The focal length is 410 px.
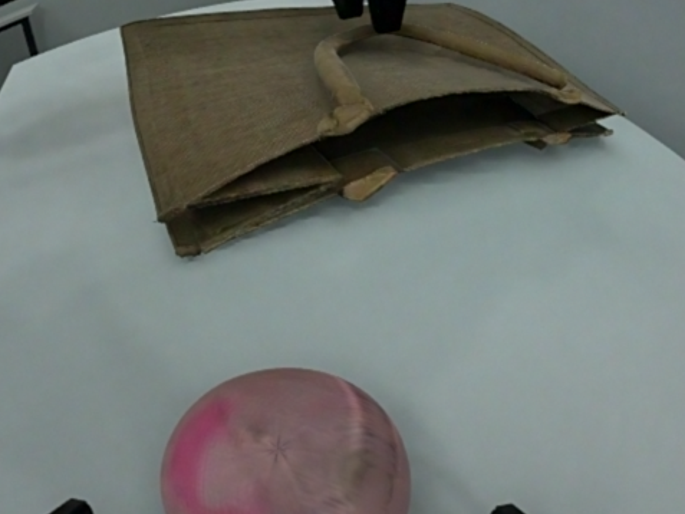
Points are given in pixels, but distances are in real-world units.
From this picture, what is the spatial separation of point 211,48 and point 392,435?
32.2 cm

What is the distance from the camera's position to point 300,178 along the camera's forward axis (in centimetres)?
20.4

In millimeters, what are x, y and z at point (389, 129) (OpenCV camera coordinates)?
(33, -85, 267)

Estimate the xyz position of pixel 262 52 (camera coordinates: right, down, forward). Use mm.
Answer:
(-61, -167, 301)

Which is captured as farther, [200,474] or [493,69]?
[493,69]

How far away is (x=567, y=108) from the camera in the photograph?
30.2 cm

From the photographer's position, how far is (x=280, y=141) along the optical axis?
0.615 ft

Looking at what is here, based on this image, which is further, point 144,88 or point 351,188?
point 144,88

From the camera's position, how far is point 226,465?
78 mm

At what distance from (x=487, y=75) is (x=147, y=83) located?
0.759ft

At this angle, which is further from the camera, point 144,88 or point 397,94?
point 144,88

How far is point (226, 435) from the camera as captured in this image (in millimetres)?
84

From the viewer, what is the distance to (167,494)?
0.082 metres

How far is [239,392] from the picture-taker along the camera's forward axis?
96 mm

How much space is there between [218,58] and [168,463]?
0.294 meters

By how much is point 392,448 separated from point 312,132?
0.145m

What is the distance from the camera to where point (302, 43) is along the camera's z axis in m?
0.319
